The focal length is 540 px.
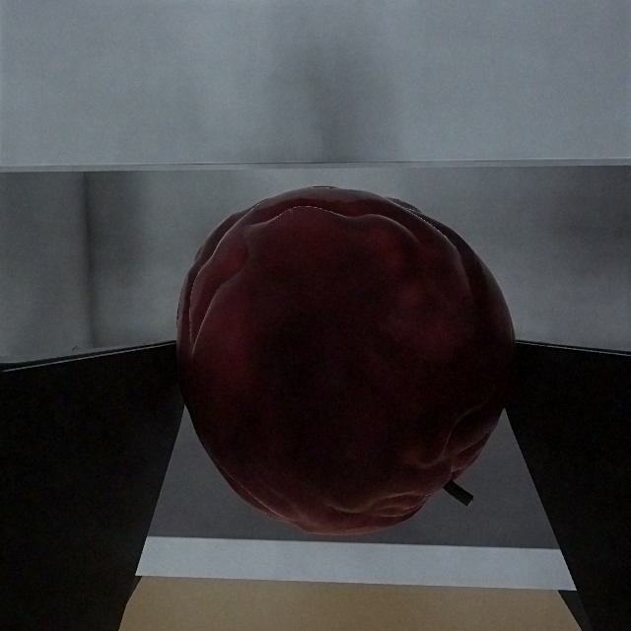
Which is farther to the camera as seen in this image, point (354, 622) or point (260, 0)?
point (354, 622)

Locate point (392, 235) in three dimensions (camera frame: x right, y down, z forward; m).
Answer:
(0.013, -0.013, 0.090)

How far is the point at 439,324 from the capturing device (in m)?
0.089

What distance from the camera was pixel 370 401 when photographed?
0.087 metres

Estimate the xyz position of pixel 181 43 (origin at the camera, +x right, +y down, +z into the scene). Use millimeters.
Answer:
(-37, -76, 152)

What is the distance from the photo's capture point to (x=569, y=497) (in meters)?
0.092

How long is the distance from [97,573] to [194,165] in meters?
0.115

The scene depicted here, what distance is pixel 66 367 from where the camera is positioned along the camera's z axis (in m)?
0.066

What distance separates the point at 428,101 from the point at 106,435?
12.3 cm

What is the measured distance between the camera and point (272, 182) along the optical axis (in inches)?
12.67

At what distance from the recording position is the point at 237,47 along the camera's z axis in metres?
0.152

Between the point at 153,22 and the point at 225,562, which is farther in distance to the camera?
the point at 225,562

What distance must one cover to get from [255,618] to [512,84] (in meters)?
0.715

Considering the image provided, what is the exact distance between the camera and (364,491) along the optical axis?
0.317ft

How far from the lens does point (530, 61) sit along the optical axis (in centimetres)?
14.9

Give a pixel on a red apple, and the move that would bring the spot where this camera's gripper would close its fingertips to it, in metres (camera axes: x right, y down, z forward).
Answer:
(341, 368), offset (-0.001, -0.001, -0.036)

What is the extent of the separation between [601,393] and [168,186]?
0.954 feet

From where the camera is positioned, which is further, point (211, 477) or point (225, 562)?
point (211, 477)
